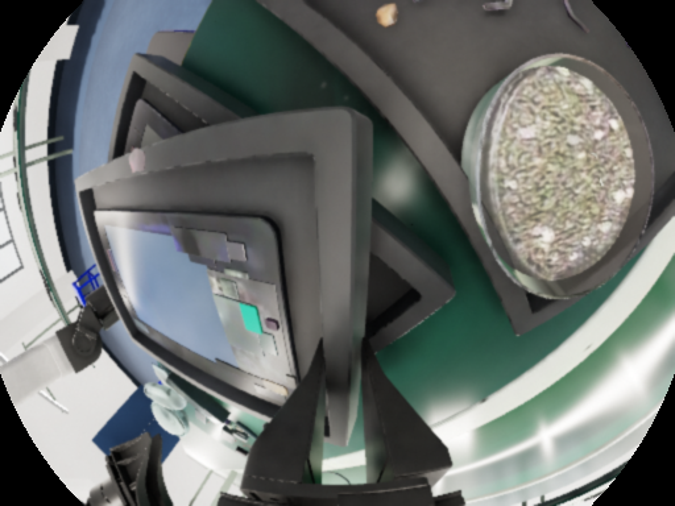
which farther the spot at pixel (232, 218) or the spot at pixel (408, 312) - The spot at pixel (408, 312).
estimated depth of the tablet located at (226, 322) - 0.139 m.
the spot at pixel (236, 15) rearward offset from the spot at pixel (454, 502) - 0.062 m.
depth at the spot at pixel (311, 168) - 0.091 m.
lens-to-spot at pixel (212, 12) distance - 0.105 m.
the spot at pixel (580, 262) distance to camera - 0.087 m.
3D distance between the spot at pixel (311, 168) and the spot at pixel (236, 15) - 0.148 m.
